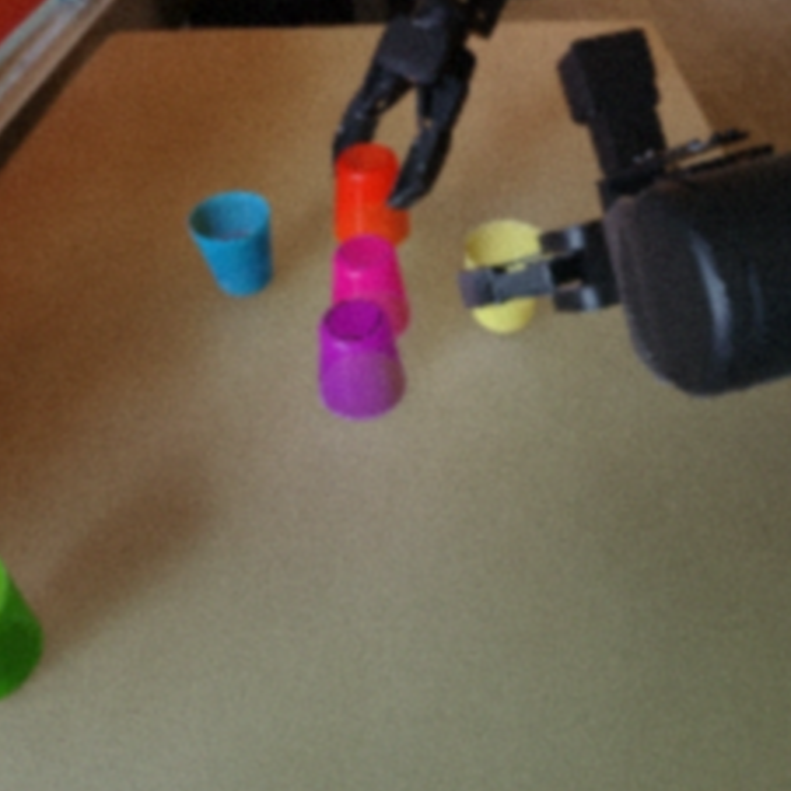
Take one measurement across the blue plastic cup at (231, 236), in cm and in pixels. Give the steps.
Actual size ≈ 10.3 cm
Endpoints: (231, 192), (231, 294)
Size in the image = 294 - 192 = 102 px
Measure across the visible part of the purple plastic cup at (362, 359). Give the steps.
Actual size ≈ 10.5 cm
Endpoints: (362, 297), (362, 420)
Size in the image = 420 - 297 = 123 px
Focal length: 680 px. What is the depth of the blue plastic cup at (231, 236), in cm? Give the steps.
Depth = focal length · actual size / size in the image = 680 · 10.3 / 102 = 68.7 cm
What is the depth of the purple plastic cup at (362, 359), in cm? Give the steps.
Depth = focal length · actual size / size in the image = 680 · 10.5 / 123 = 58.0 cm
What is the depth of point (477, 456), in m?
0.555
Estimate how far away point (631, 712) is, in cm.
42.2
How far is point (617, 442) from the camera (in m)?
0.560
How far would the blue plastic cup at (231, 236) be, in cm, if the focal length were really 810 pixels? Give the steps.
Depth = focal length · actual size / size in the image = 810 · 10.3 / 102 = 81.8 cm
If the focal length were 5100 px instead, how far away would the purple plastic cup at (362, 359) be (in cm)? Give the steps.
Depth = focal length · actual size / size in the image = 5100 · 10.5 / 123 = 435.4 cm
